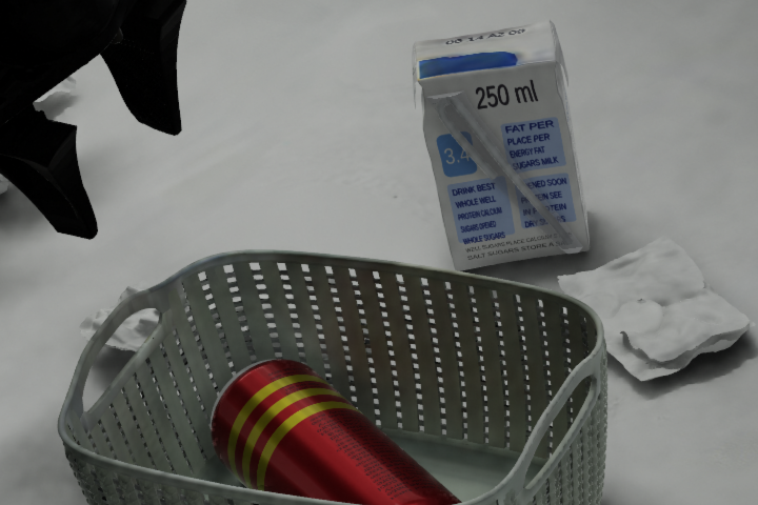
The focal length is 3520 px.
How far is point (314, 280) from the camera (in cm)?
151.6
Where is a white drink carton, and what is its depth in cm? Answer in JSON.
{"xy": [487, 102], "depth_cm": 158.5}
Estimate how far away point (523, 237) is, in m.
1.633
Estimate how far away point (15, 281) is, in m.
1.711
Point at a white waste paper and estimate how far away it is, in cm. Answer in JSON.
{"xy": [652, 336], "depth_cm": 155.8}
